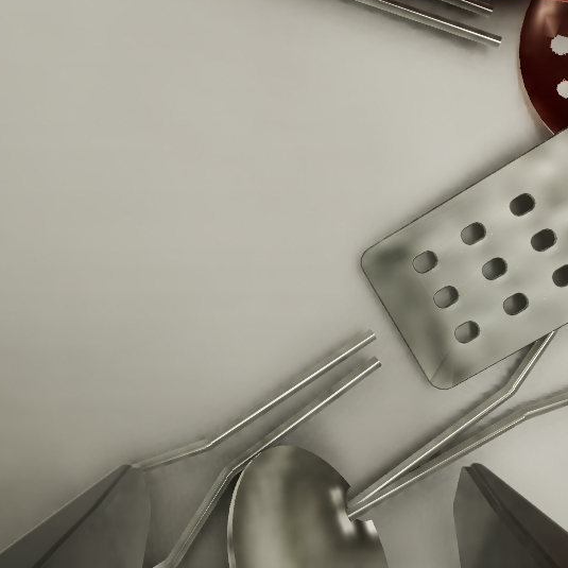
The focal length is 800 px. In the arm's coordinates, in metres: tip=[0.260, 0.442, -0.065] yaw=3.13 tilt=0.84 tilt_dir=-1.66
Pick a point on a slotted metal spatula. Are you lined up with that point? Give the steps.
Slotted metal spatula: pixel (567, 175)
Going straight down, the gripper lands at: (293, 462)
Offset right in the image ≈ 0.045 m
Offset up in the image ≈ 0.048 m
Image right, in the arm's axes = (cos(yaw), sin(yaw)) = (cos(3.13), sin(3.13)) = (-1.000, 0.012)
Image up, in the arm's axes = (-sin(yaw), cos(yaw)) = (-0.012, -1.000)
Move = offset right · image right + offset up · image up = 0.045 · (-1.000, 0.012) + 0.048 · (-0.012, -1.000) = (-0.046, -0.047) m
Goal = tip + move = (0.260, 0.442) + (-0.046, -0.047) = (0.214, 0.395) m
Distance to move = √((-0.046)² + (-0.047)²) = 0.066 m
Lined up (within 0.02 m)? 0.066 ≥ 0.02, so no
